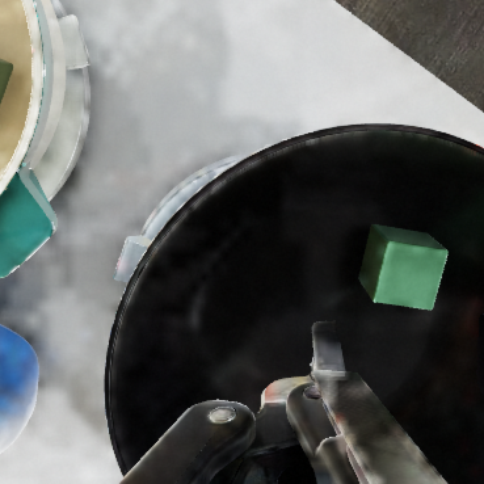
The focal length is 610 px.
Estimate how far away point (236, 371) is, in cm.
25.9
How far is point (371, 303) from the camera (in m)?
0.264
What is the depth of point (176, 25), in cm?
25.7
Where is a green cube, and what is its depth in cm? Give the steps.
Location: (395, 251)
Edges: (363, 258), (441, 276)
Size in the image = √((441 − 363)² + (276 − 258)²) = 80 px
True size ≈ 3.3 cm
Depth = focal length × true size ÷ size in the image = 610 × 3.3 ÷ 80 = 25.2 cm
